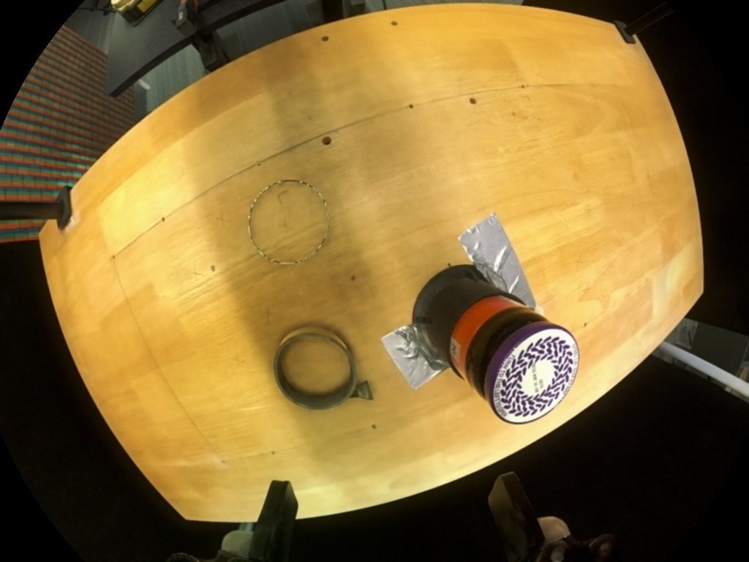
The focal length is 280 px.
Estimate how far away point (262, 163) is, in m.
0.237
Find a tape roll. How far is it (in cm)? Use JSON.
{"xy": [339, 399], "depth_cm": 25.7}
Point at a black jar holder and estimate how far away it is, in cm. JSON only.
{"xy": [432, 312], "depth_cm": 24.4}
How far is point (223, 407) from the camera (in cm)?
27.2
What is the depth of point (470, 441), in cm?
29.6
